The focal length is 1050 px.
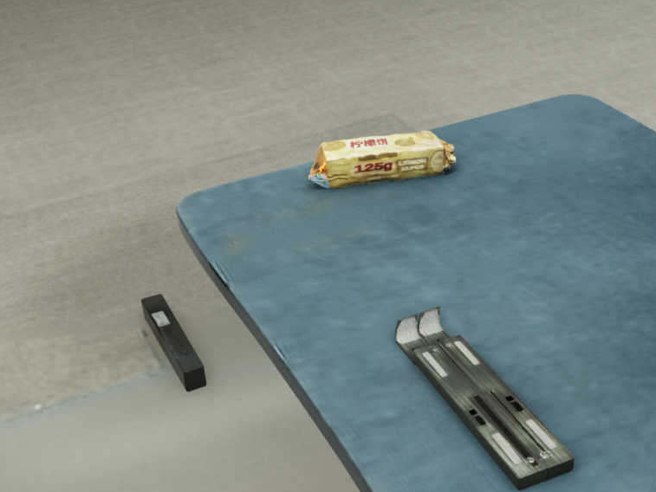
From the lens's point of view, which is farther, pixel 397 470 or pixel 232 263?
pixel 232 263

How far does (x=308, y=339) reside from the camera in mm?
1216

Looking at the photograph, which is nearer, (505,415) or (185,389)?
(505,415)

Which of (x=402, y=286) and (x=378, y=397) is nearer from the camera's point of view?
(x=378, y=397)

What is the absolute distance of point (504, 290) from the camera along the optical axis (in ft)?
4.171

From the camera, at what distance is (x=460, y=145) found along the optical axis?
5.273 feet

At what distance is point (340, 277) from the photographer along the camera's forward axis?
132.2 centimetres

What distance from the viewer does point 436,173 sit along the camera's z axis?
1.526m

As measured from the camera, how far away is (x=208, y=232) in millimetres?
1439

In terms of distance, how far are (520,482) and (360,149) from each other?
0.645 meters

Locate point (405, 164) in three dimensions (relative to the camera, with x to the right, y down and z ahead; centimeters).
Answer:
(11.2, -11.9, 150.8)

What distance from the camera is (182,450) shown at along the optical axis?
2.201m

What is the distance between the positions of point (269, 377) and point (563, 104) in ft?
3.291

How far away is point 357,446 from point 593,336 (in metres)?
0.313

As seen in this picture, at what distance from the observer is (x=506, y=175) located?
1517mm

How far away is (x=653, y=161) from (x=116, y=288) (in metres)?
1.611

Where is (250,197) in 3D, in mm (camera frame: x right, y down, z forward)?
(-111, -70, 1514)

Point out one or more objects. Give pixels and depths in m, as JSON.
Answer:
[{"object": "yellow biscuit package", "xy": [354, 158], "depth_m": 1.490}, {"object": "folding laptop stand", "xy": [514, 433], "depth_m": 1.034}]
